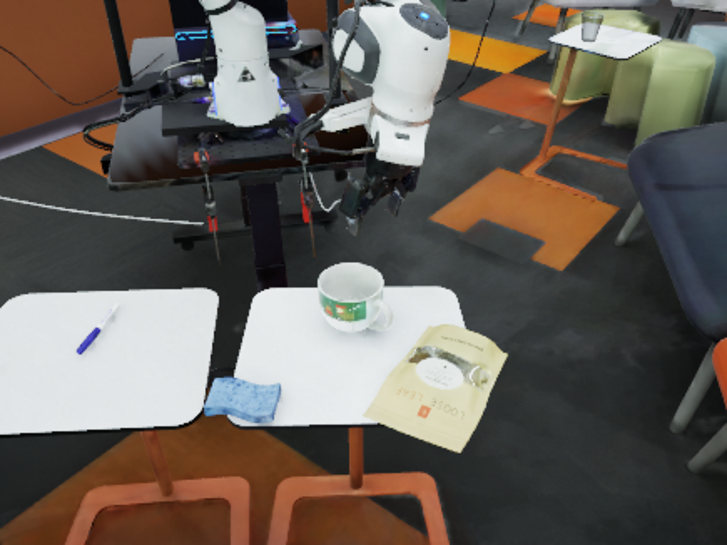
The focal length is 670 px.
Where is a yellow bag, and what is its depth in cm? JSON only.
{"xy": [427, 403], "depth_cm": 108.0}
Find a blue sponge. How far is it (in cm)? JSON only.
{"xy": [241, 400], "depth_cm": 106.5}
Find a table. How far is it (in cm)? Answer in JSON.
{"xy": [32, 353], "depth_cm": 116.6}
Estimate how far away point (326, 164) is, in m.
1.463
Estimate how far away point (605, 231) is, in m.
2.768
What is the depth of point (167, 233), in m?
2.648
